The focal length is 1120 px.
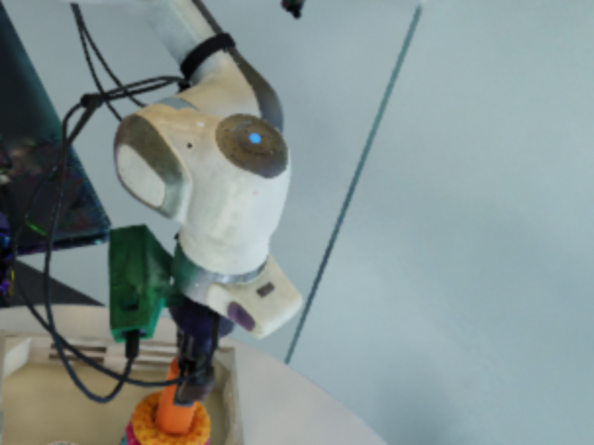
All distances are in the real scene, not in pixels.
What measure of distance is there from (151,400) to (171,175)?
363mm

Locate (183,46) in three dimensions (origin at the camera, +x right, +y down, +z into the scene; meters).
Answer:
(-0.114, -0.176, 1.116)

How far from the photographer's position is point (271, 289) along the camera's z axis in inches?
42.12

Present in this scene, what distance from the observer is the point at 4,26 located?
1.985 meters

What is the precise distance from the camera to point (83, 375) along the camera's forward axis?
4.715 feet

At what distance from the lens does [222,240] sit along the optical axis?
1015mm

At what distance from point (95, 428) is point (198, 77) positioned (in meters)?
0.499

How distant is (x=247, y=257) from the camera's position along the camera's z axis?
1042 millimetres

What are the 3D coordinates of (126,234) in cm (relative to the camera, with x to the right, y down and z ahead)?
(-17.1, 1.2, 111.8)

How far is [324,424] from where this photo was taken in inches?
58.54

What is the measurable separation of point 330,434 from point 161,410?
0.315m

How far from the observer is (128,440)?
1.268m

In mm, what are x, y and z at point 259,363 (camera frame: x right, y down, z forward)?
(-51, 192, 1534)

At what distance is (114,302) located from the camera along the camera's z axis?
105.7cm

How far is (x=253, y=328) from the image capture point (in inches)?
41.51

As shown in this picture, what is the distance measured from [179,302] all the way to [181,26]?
0.272 m
